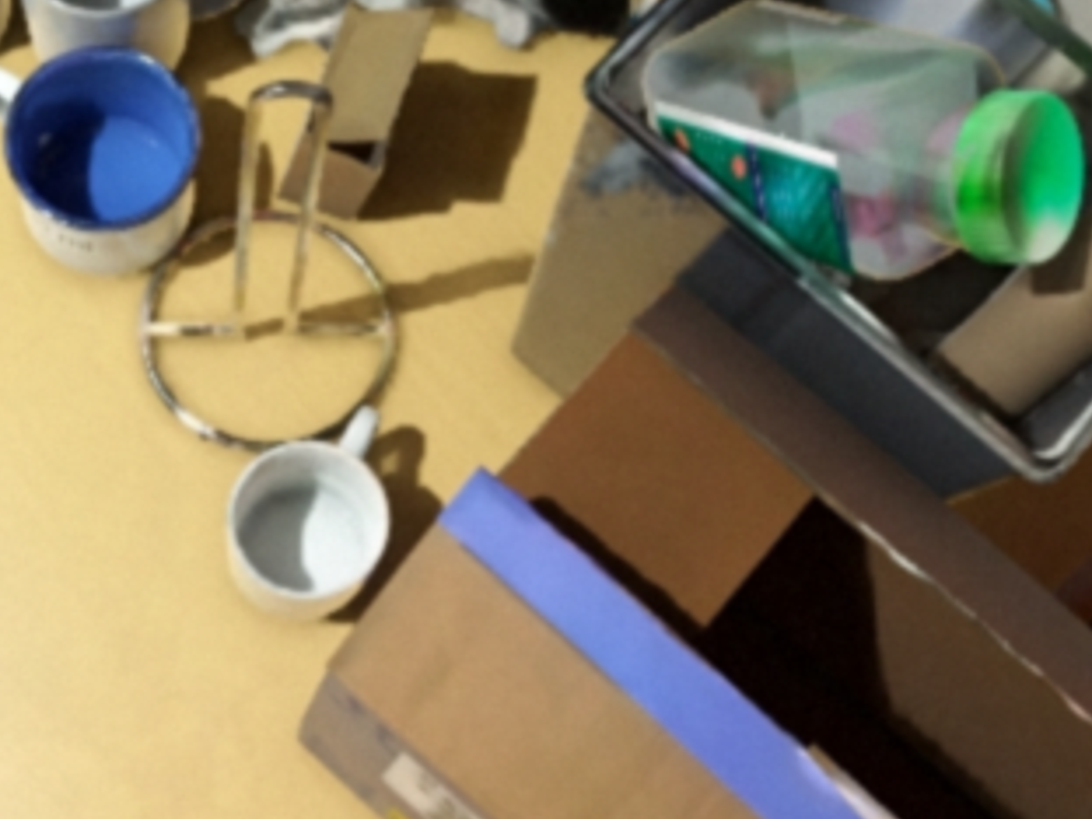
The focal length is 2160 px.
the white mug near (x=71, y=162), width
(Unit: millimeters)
96 mm
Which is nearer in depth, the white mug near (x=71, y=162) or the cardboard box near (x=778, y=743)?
the cardboard box
